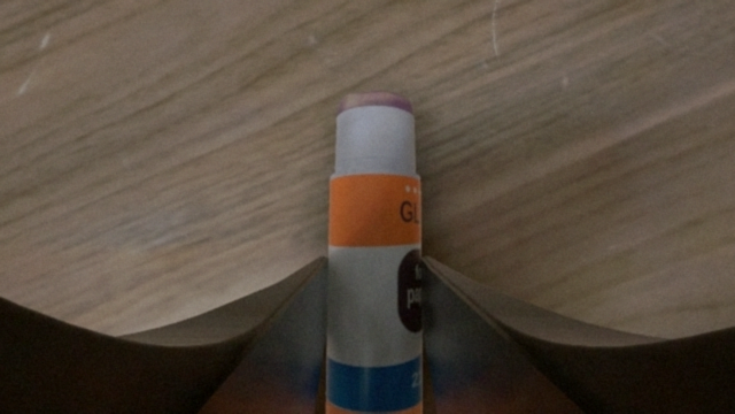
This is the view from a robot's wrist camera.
### Less than 10 cm from the camera: is that where the point at [76, 254] is? (Y/N)
N

### Quick one: the point at [581, 288] or the point at [356, 211], which is farther out from the camera?
The point at [581, 288]

### Which is closer to where the photo was taken from, the point at [227, 313] or the point at [93, 323]?
The point at [227, 313]

### Give me the range from the camera to the point at [109, 209]. I need it in centimeters.
Around 13.5 cm

### Give the depth of the point at [45, 258] relative to the camera. I need it in centimeters.
Around 13.2 cm

### what's the real distance the point at [76, 254] to the point at [93, 323]
I need it in centimeters.
Around 2.4 cm

